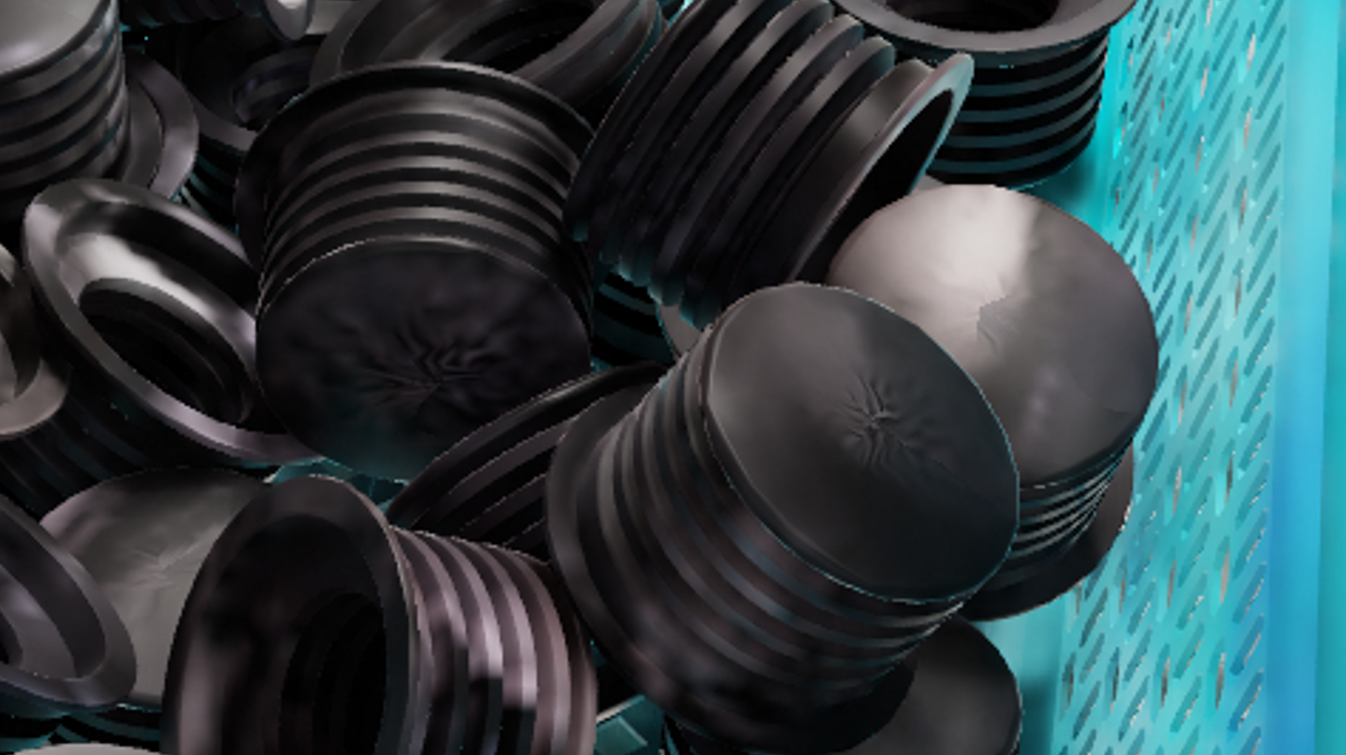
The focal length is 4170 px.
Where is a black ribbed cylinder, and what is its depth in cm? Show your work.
Pixel: (731, 563)
Endpoints: (623, 678), (948, 353)
Size in pixels = √((948 - 623)² + (678 - 353)²) = 460 px
Physical size ≈ 4.0 cm
Depth = focal length × physical size / size in pixels = 4170 × 4.0 / 460 = 36.3 cm
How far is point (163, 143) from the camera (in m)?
0.434
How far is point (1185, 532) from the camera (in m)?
0.372
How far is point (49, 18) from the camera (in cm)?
40.8
